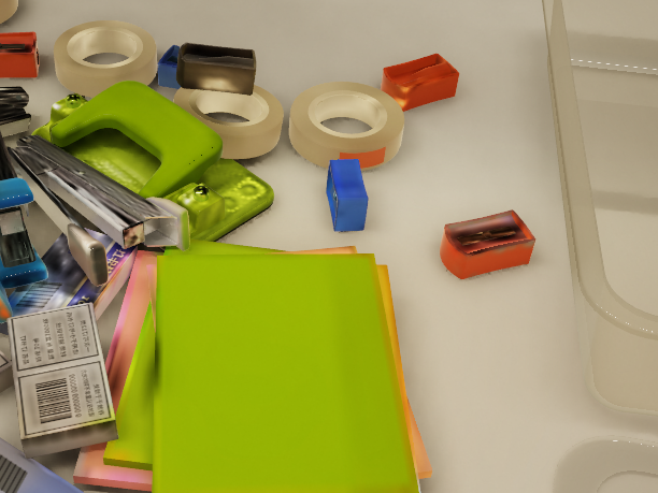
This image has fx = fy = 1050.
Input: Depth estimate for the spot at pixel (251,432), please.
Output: Estimated at 32 cm.
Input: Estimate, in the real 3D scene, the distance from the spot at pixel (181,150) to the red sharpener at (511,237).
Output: Straight line: 13 cm.
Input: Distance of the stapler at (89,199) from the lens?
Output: 39 cm.
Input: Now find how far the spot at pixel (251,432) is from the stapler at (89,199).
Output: Roughly 12 cm.
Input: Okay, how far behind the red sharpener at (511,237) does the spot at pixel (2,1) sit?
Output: Looks like 9 cm.
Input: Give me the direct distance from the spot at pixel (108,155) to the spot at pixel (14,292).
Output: 9 cm
